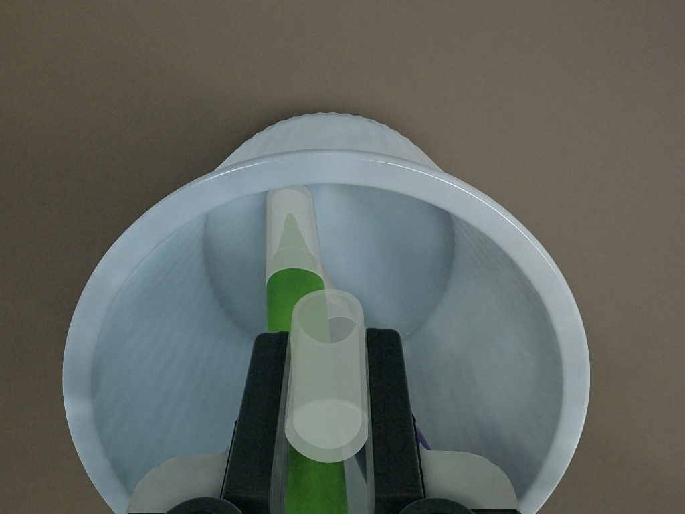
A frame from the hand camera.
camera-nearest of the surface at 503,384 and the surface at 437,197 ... The surface at 437,197
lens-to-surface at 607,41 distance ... 0.168 metres
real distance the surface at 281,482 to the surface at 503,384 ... 0.059 metres
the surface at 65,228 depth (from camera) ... 0.184 metres
